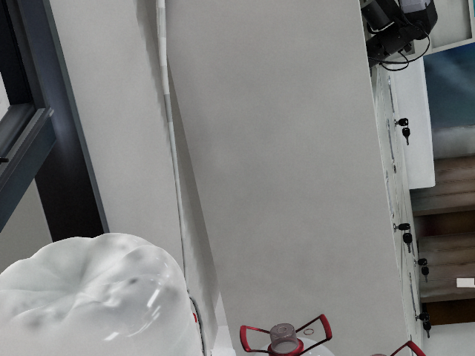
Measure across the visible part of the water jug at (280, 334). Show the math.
Actual size ≈ 21.0 cm
Edge pixels: (239, 334), (332, 334)
Size in the image = 332 - 239 = 93 px
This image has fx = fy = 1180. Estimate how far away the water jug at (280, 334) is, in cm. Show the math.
Distance = focal length × actual size / size in the image = 1180 × 21.0 / 93 = 266.5 cm
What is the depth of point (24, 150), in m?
2.37
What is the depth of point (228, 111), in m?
2.58
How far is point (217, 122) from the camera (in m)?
2.59
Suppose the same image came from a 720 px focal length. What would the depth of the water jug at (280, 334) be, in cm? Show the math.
Distance = focal length × actual size / size in the image = 720 × 21.0 / 93 = 162.6 cm
